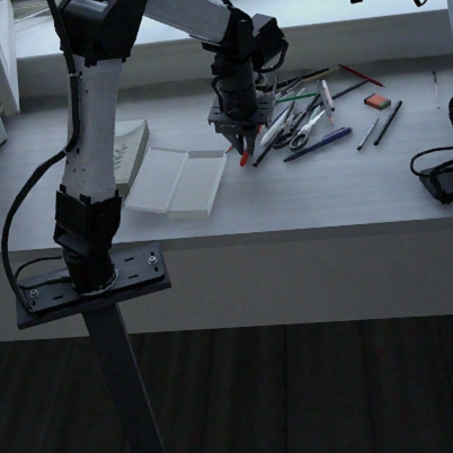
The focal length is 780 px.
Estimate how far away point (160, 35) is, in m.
1.563
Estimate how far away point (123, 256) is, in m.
1.169
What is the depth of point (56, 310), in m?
1.111
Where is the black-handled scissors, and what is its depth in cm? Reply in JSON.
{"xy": [291, 141], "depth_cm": 135.2}
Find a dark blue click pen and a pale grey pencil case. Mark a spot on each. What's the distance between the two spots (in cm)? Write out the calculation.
Dark blue click pen: at (330, 139), depth ≈ 135.0 cm
Pale grey pencil case: at (184, 188), depth ≈ 131.4 cm
Gap across the image ≈ 26.5 cm
Depth gap = 135.0 - 131.4 = 3.6 cm
Straight-line distance = sqrt(gap across the image^2 + depth gap^2) = sqrt(26.5^2 + 3.6^2) = 26.7 cm
